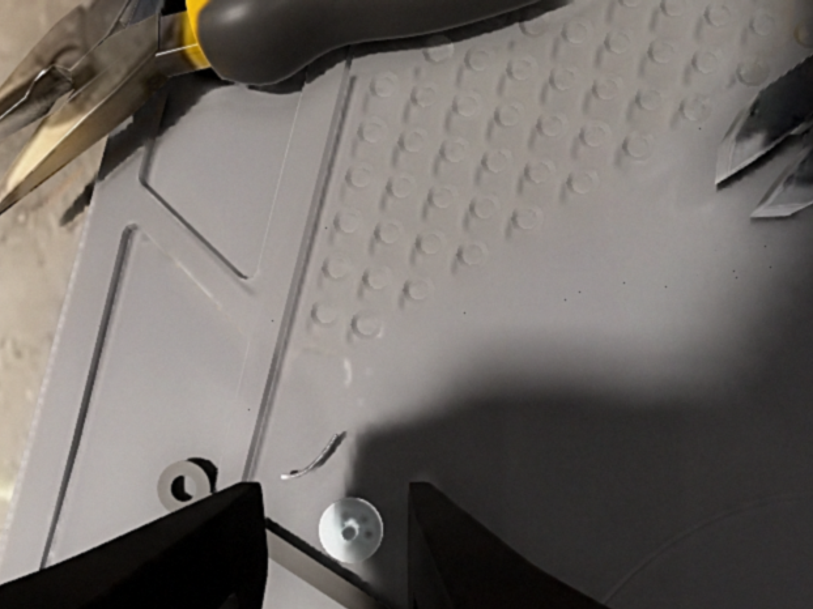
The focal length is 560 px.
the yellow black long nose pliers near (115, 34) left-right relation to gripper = left
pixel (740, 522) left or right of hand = right
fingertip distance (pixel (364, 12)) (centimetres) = 8
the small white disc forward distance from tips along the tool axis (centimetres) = 2
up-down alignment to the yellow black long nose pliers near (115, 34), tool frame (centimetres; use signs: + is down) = -6
